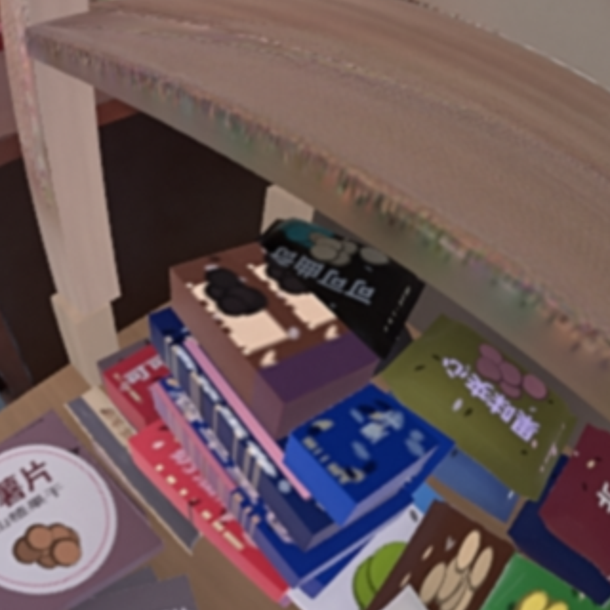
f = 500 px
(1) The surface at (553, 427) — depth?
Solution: Maybe 366 mm.
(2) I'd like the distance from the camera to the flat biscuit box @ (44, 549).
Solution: Around 260 mm.
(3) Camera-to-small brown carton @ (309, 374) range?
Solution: It's roughly 205 mm from the lens.
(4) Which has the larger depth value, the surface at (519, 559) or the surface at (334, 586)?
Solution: The surface at (334, 586), it's more distant.
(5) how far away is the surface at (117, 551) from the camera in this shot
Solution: Approximately 270 mm.
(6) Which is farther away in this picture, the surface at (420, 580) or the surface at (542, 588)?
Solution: the surface at (420, 580)
